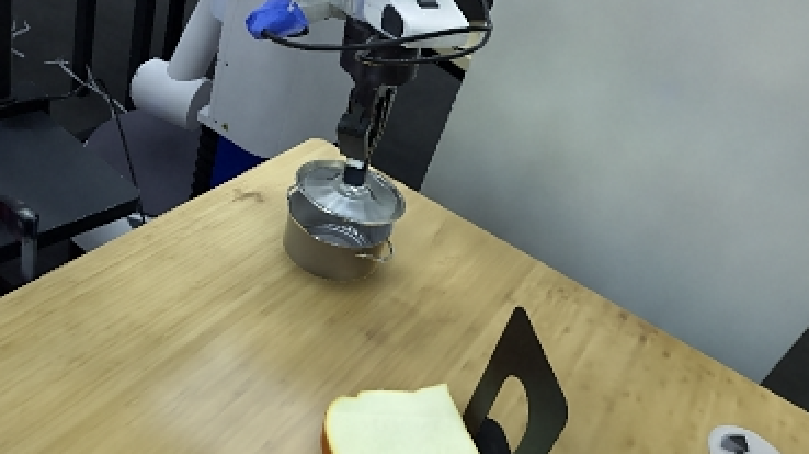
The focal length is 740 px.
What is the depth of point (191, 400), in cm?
63.8
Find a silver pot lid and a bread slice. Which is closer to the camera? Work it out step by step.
Silver pot lid: at (382, 205), depth ≈ 78.1 cm
Bread slice: at (389, 437), depth ≈ 63.1 cm
Depths: 63.1 < 78.1
Closer to the camera: bread slice
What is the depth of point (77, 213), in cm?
88.8
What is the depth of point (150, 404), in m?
0.624
